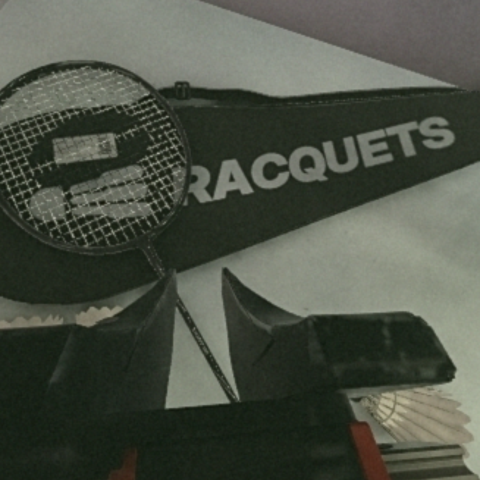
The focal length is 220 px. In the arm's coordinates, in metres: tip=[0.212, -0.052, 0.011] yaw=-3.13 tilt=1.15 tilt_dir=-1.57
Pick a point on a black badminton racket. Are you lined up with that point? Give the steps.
Black badminton racket: at (3, 94)
Where the gripper would land if lowered vertically: (199, 282)
Error right in the picture ≈ -0.211 m
Error up in the picture ≈ 0.213 m
Picture right, in the arm's axes = (cos(yaw), sin(yaw)) = (cos(-3.13), sin(-3.13)) = (-1.000, -0.012)
Picture up, in the arm's axes = (-sin(yaw), cos(yaw)) = (0.012, -1.000)
Move = error right × picture right + error up × picture up = -0.211 × (-1.000, -0.012) + 0.213 × (0.012, -1.000) = (0.214, -0.210) m
New position = tip + move = (0.212, -0.052) + (0.214, -0.210) = (0.426, -0.262) m
Distance to move = √(0.214² + (-0.210)²) = 0.300 m
Lined up (within 0.02 m)? 0.300 ≥ 0.02, so no
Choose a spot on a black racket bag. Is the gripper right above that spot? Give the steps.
Black racket bag: at (398, 132)
Where the gripper would land if lowered vertically: (199, 282)
Error right in the picture ≈ 0.264 m
Error up in the picture ≈ 0.183 m
Picture right, in the arm's axes = (cos(yaw), sin(yaw)) = (cos(-3.13), sin(-3.13)) = (-1.000, -0.012)
Picture up, in the arm's axes = (-sin(yaw), cos(yaw)) = (0.012, -1.000)
Move = error right × picture right + error up × picture up = 0.264 × (-1.000, -0.012) + 0.183 × (0.012, -1.000) = (-0.262, -0.186) m
New position = tip + move = (0.212, -0.052) + (-0.262, -0.186) = (-0.050, -0.238) m
Distance to move = √((-0.262)² + (-0.186)²) = 0.321 m
Lined up (within 0.02 m)? 0.321 ≥ 0.02, so no
